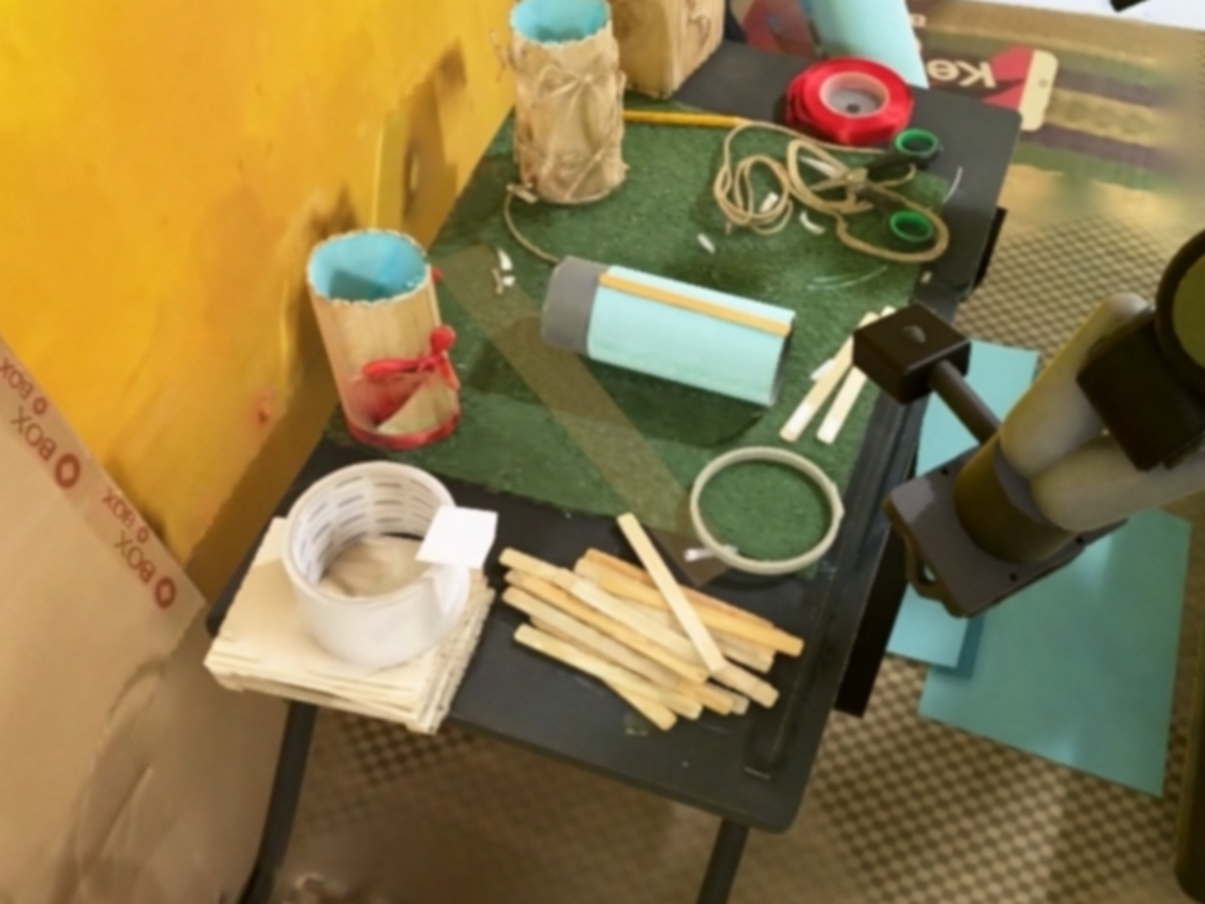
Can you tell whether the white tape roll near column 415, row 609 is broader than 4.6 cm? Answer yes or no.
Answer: Yes.
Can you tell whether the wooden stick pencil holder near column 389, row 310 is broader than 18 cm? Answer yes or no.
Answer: No.
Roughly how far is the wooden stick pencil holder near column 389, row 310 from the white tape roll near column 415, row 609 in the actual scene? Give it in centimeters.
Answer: 18.2 cm.
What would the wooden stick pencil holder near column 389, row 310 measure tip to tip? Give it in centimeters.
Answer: 14.4 cm.
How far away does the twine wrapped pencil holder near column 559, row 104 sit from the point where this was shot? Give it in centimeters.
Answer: 94.1 cm.
